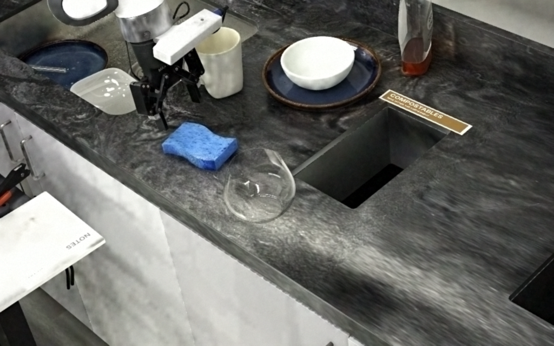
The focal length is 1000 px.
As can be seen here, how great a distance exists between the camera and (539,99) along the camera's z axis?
70.26 inches

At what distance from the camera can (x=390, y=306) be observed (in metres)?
1.458

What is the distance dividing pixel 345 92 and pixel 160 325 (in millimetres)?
647

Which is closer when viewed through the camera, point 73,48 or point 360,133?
point 360,133

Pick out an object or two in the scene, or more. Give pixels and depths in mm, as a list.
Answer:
- white bowl (301,58): 1909 mm
- blue sponge (190,135): 1781 mm
- clear soap bottle (414,48): 1827 mm
- clear rounded container (247,186): 1554 mm

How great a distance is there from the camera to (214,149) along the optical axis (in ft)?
5.717

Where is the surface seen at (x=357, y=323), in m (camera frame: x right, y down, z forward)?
(0.116, 0.217, 1.442)

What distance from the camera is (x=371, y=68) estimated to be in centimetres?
188.8

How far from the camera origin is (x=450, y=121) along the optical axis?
176.4cm

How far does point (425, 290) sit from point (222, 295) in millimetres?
431

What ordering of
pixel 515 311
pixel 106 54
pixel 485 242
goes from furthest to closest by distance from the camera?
pixel 106 54, pixel 485 242, pixel 515 311

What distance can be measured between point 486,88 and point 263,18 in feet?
1.710

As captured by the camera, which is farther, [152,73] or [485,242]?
[152,73]

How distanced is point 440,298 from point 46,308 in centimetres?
156.2

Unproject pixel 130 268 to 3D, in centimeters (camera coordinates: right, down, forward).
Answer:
(-30.1, 19.6, 204.0)

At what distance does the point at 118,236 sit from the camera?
1.987m

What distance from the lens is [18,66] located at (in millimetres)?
2066

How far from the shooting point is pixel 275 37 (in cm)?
203.9
